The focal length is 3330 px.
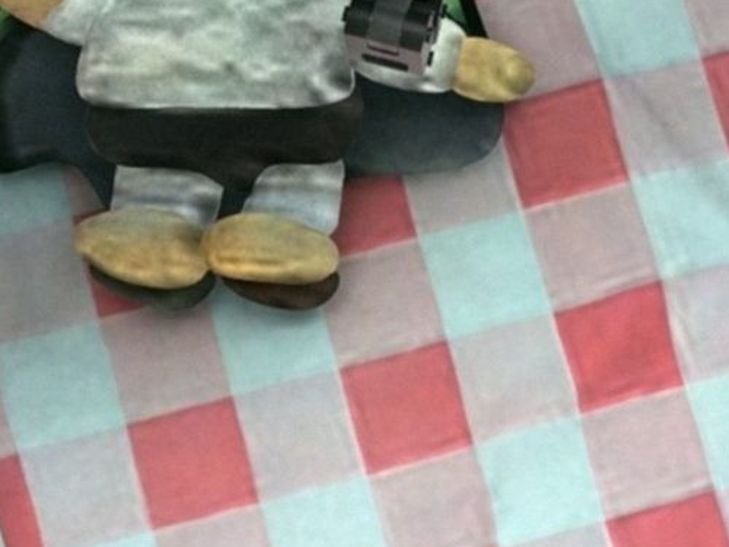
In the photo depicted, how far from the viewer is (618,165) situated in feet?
4.08

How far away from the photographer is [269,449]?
1220 millimetres

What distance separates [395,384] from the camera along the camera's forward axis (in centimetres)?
122.6

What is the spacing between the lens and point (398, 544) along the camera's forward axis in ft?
3.98

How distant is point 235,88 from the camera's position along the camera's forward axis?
47.29 inches

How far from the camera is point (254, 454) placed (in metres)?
1.22

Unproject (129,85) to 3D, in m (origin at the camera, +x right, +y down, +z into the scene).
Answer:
(-0.085, -0.068, 1.201)

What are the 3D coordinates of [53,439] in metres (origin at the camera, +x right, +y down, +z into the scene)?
(-0.114, 0.061, 1.220)

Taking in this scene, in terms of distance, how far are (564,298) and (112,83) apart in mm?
185

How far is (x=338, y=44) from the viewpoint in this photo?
1215 mm

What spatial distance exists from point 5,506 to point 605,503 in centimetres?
21.9

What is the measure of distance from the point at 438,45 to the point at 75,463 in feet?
0.66

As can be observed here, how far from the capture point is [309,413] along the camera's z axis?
122.3 centimetres

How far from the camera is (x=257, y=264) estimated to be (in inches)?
47.02

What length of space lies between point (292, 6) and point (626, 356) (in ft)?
0.58

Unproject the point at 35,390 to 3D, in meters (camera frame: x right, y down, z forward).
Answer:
(-0.121, 0.043, 1.224)
